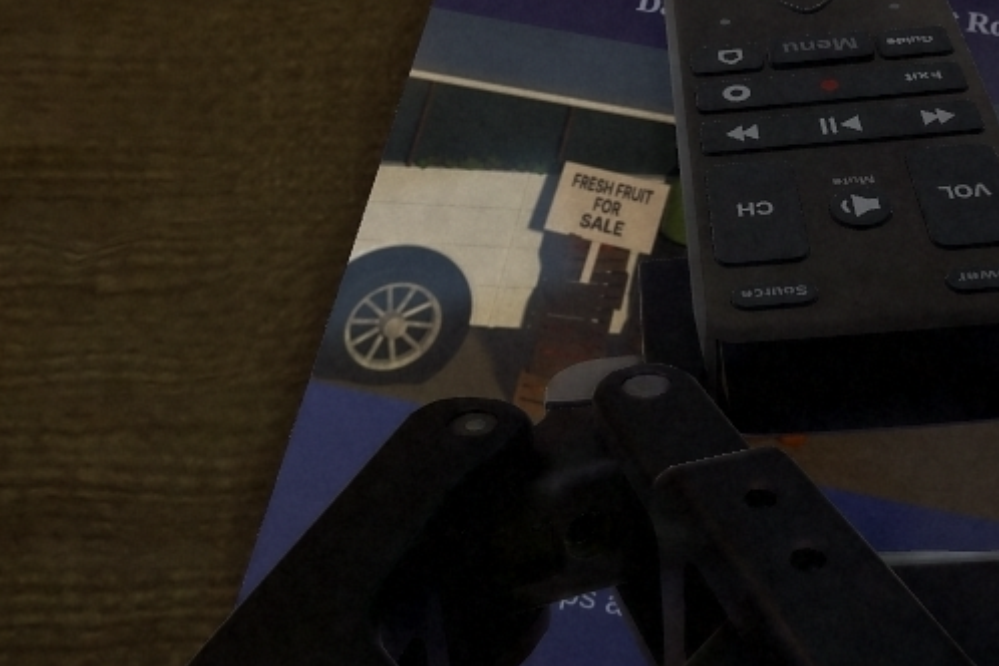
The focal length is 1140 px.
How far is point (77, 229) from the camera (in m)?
0.245
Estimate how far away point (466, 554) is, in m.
0.119
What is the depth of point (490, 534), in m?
0.117
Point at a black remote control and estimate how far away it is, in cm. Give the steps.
Position in the image: (885, 147)
Endpoints: (674, 110), (980, 79)
Span in pixels = √((980 - 674)² + (110 - 79)²) = 308 px
True span ≈ 4.3 cm
Distance = focal length × true span / span in pixels = 1140 × 4.3 / 308 = 15.9 cm
